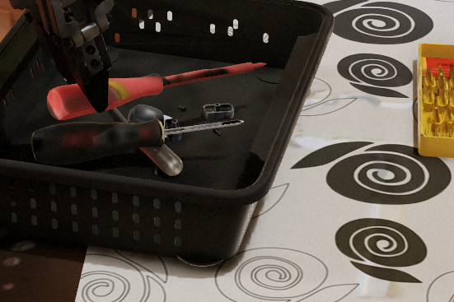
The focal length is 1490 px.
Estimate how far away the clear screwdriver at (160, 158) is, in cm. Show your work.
Physical size ≈ 1.3 cm
Endpoints: (155, 164), (170, 149)
Size in pixels = √((170 − 155)² + (164 − 149)²) = 21 px
Distance from the camera = focal length × physical size ÷ size in pixels = 1490 × 1.3 ÷ 21 = 92.2 cm
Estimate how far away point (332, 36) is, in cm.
107.4
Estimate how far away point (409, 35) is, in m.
1.080
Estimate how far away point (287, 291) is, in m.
0.809
